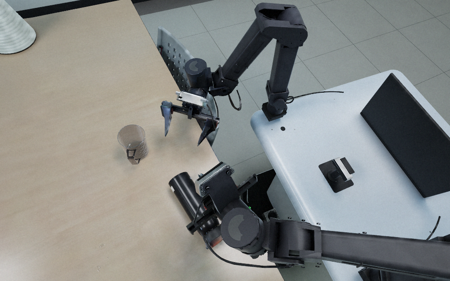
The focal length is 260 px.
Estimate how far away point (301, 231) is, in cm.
40.9
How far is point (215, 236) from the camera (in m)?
0.67
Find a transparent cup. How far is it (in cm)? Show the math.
Position in the image: (136, 141)
Edges: (125, 126), (143, 158)
Size in pixels = √((143 − 125)² + (158 − 126)²) = 37 px
Physical size ≈ 11.8 cm
Distance from the camera = focal length × physical size ÷ size in pixels = 260 × 11.8 ÷ 37 = 82.9 cm
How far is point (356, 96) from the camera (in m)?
1.09
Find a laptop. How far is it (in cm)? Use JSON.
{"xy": [422, 148], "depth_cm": 81.0}
